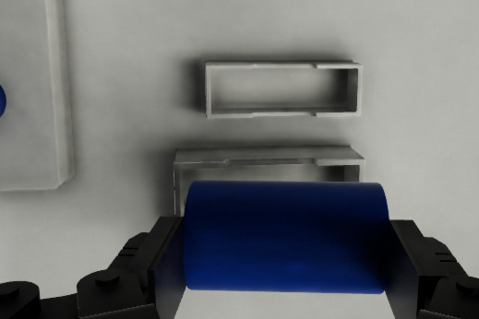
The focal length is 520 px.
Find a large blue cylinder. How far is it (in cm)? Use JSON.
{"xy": [329, 236], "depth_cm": 14.4}
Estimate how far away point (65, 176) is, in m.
0.183
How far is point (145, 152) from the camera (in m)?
0.193
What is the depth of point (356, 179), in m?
0.185
